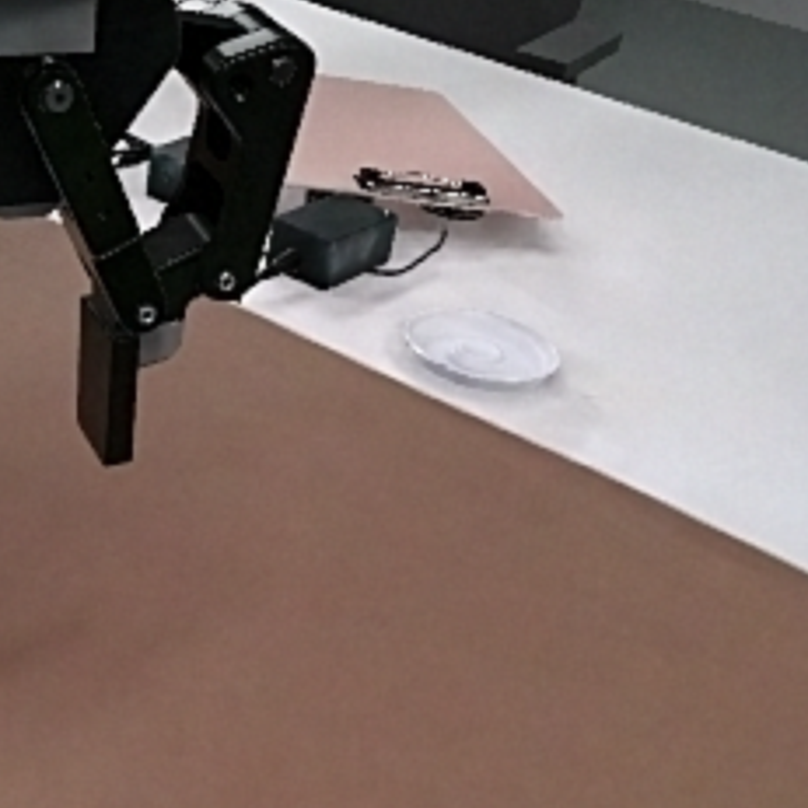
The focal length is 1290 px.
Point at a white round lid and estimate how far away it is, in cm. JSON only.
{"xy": [452, 348], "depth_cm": 80.9}
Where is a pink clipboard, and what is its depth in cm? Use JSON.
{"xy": [438, 166], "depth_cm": 100.5}
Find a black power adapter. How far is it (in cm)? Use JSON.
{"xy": [327, 246], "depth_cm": 84.0}
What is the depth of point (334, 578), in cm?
59.3
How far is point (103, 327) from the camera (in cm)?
29.7
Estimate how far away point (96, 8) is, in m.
0.242
